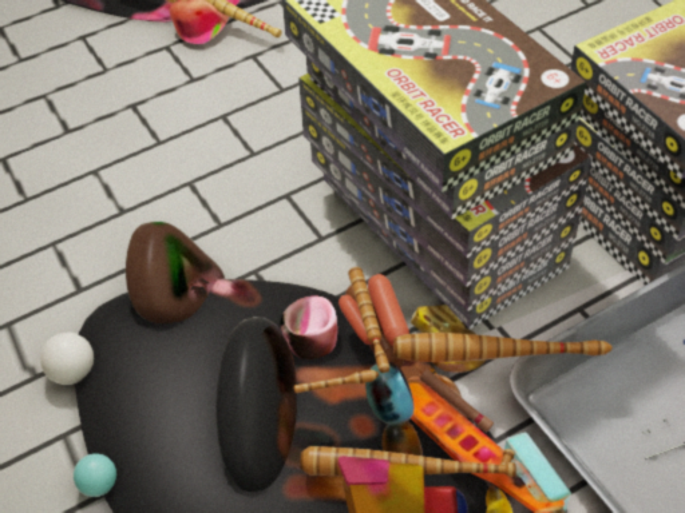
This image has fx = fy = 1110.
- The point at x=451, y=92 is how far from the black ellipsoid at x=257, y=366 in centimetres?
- ~27.3 cm.
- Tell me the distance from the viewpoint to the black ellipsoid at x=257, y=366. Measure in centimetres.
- ~91.7 cm.
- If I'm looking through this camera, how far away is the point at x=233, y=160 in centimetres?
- ~115.1 cm.
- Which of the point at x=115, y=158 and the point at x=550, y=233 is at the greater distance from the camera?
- The point at x=115, y=158.
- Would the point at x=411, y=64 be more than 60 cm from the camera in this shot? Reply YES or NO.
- YES.
